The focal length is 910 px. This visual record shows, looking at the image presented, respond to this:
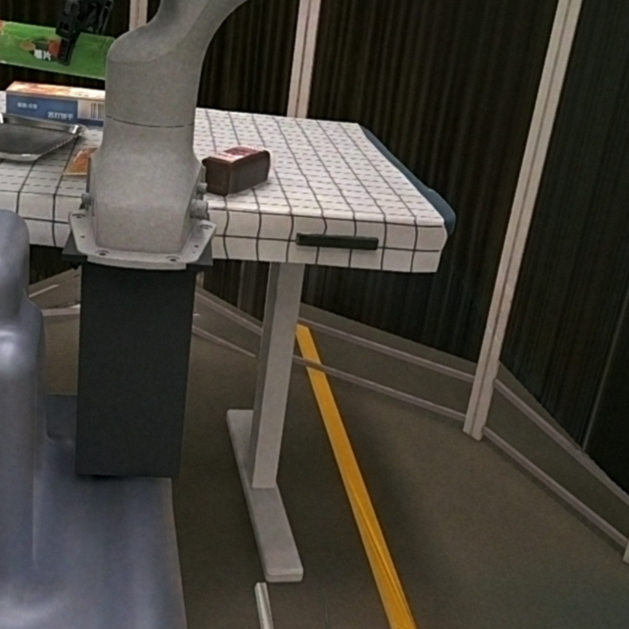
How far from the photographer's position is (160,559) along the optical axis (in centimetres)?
108.8

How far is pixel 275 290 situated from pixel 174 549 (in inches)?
26.33

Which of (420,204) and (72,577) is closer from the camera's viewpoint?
(72,577)

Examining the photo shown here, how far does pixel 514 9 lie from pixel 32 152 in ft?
3.618

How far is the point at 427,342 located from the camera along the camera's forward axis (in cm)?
228.6

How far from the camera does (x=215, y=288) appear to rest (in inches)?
100.06

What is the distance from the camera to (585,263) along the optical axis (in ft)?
6.313

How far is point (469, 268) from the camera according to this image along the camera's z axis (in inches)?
85.71

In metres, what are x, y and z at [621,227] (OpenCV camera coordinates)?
(0.609, -0.173, 1.834)

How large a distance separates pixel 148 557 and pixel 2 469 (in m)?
0.232

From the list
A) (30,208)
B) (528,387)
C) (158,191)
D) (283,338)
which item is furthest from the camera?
(528,387)

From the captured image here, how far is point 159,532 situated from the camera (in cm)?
113.8

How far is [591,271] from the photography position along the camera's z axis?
191.2cm

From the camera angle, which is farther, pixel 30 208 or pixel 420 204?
pixel 420 204

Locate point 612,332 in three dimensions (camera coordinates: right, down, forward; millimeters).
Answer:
(605, 36, 1878)

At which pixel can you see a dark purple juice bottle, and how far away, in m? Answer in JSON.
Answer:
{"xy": [253, 162], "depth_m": 1.361}

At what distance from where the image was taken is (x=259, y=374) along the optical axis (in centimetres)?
184.8

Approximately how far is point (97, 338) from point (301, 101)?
1.257m

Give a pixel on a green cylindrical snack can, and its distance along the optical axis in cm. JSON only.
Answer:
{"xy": [24, 52], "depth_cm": 143.0}

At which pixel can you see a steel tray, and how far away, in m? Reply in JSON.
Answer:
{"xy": [29, 136], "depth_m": 1.498}
